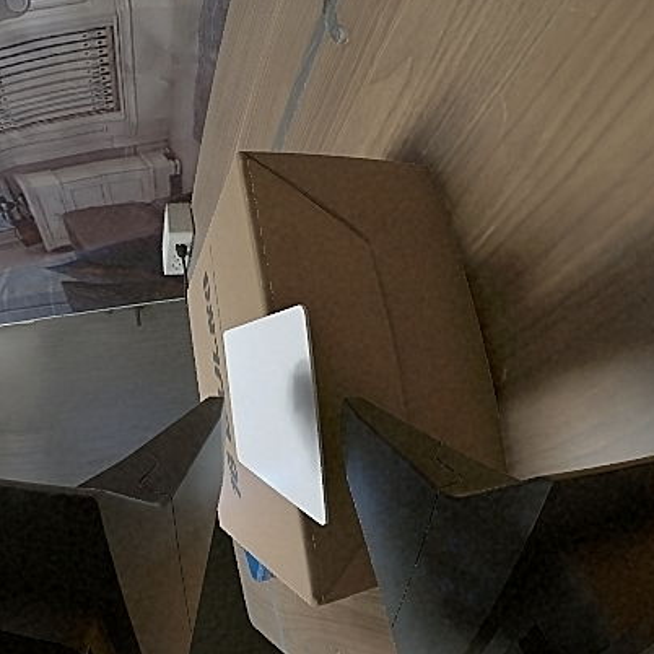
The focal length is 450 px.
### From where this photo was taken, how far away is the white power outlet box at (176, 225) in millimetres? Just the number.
723

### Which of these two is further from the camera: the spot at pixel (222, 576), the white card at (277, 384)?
spot at pixel (222, 576)

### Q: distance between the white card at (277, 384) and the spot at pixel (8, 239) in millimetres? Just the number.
788

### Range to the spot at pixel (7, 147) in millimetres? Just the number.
489

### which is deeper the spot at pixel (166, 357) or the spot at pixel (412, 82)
spot at pixel (166, 357)

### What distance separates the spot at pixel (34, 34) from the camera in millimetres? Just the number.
368

